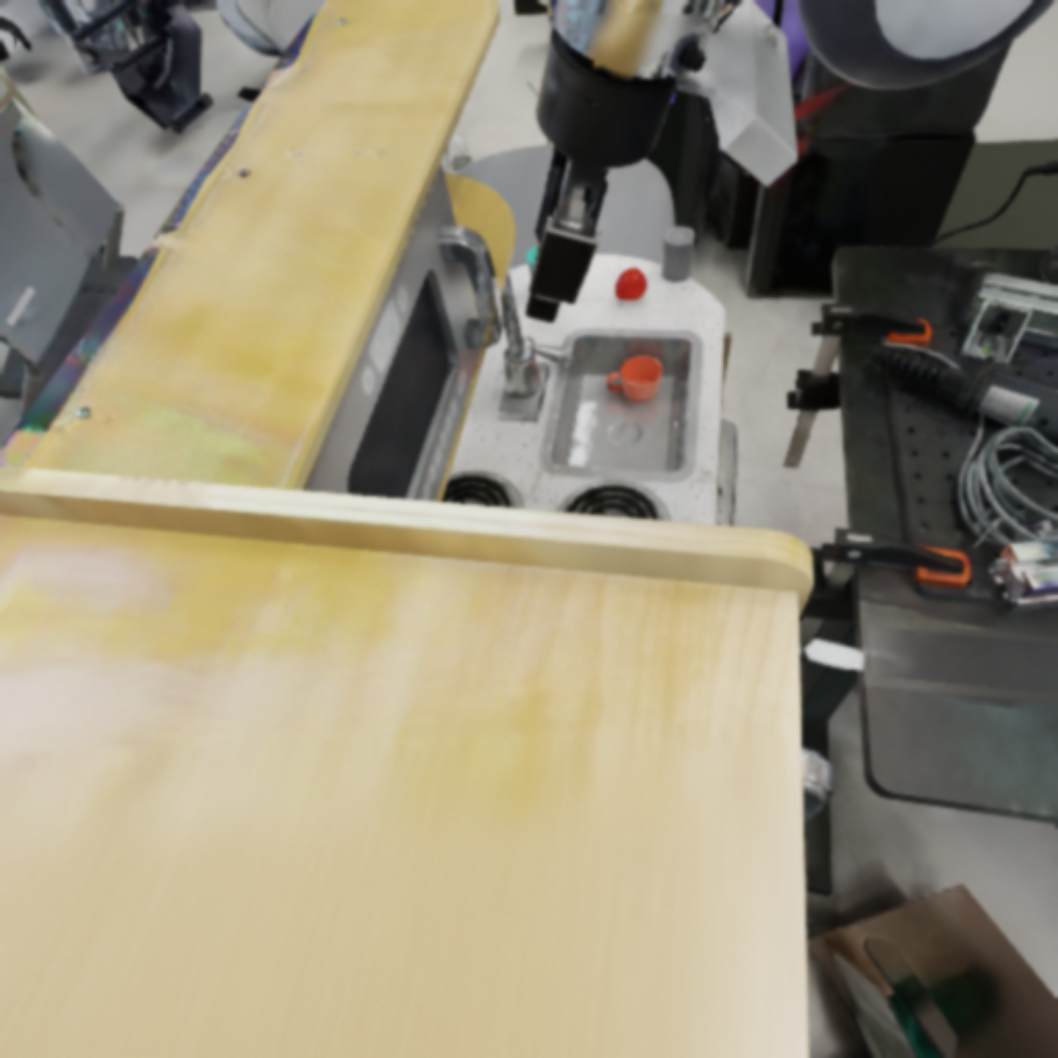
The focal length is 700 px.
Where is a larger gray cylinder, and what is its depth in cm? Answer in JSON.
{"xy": [676, 244], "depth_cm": 94.6}
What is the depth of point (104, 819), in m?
0.234
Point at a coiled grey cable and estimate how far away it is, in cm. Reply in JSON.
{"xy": [1009, 432], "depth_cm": 56.6}
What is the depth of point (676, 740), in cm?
22.7
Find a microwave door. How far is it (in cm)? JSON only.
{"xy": [424, 325], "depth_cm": 50.5}
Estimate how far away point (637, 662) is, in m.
0.242
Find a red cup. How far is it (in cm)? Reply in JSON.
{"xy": [643, 370], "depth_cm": 98.0}
